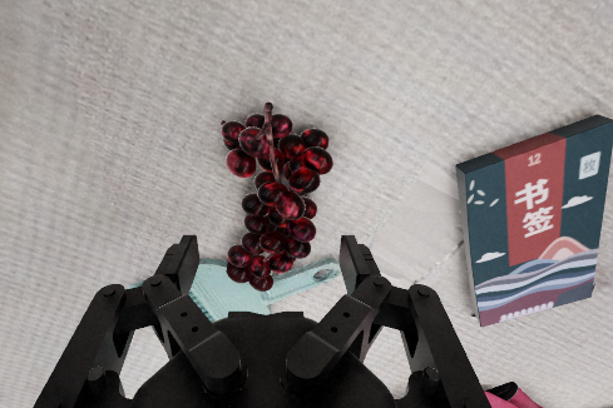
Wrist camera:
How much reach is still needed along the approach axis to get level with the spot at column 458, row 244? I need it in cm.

It's 6 cm.

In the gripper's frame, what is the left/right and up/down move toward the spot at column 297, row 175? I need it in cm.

The gripper should go 2 cm to the right and 3 cm up.

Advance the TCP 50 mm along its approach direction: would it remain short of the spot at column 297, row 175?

no

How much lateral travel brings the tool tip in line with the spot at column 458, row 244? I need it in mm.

159 mm to the right.

